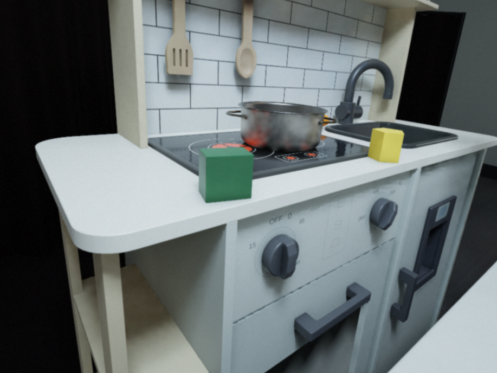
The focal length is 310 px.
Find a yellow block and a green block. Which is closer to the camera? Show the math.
Yellow block: at (379, 150), depth ≈ 40.2 cm
Green block: at (218, 181), depth ≈ 24.2 cm
Comparison: 24.2 < 40.2
Answer: green block
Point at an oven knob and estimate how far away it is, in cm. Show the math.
Position in the image: (378, 218)
Opposite edges: (376, 227), (389, 200)
Apparent span = √((389 − 376)² + (227 − 200)²) = 30 px
Physical span ≈ 3.8 cm
Depth = focal length × physical span ÷ apparent span = 310 × 3.8 ÷ 30 = 39.3 cm
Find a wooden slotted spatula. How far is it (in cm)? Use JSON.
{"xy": [181, 56], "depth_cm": 43.4}
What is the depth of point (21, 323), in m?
0.791
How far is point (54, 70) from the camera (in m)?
0.964
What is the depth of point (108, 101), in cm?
106.7
